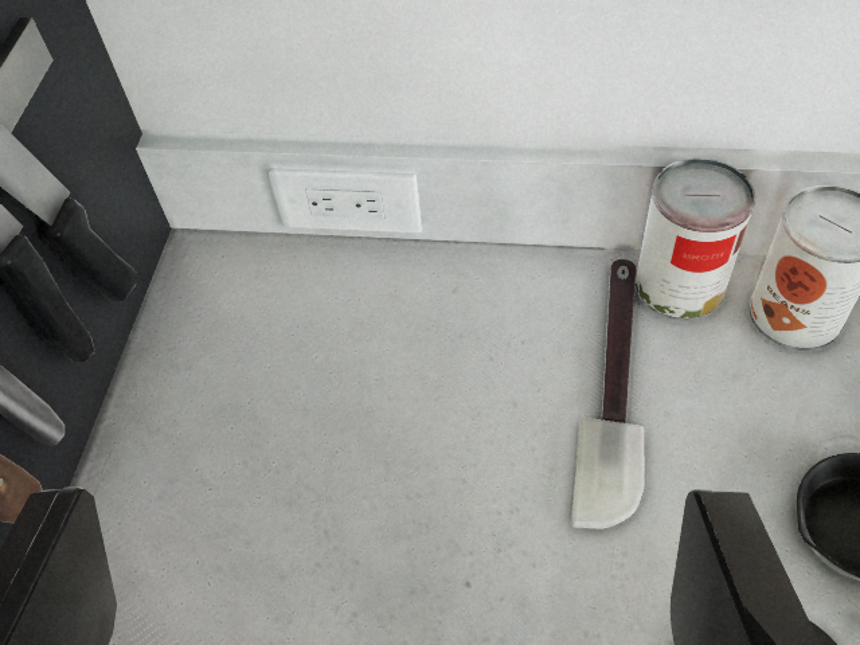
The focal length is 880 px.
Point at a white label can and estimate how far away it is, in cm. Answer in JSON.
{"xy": [810, 234], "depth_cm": 64.0}
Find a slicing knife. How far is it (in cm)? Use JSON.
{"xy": [114, 270], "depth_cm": 69.0}
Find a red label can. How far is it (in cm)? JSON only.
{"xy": [694, 202], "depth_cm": 66.6}
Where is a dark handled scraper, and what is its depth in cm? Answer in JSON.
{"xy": [621, 448], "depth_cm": 65.9}
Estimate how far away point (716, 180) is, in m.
0.678
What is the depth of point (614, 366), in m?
0.703
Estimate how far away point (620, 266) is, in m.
0.764
